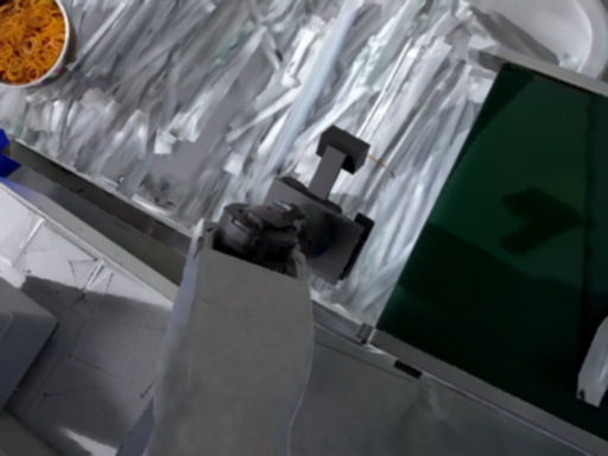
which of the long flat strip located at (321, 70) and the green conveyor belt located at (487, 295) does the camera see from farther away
It's the long flat strip.

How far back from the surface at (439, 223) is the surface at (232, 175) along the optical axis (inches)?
That's about 6 inches.

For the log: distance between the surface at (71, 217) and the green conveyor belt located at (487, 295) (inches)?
Looks like 31 inches.

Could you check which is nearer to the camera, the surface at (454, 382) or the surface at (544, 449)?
The surface at (454, 382) sits closer.

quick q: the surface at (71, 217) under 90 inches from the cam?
yes

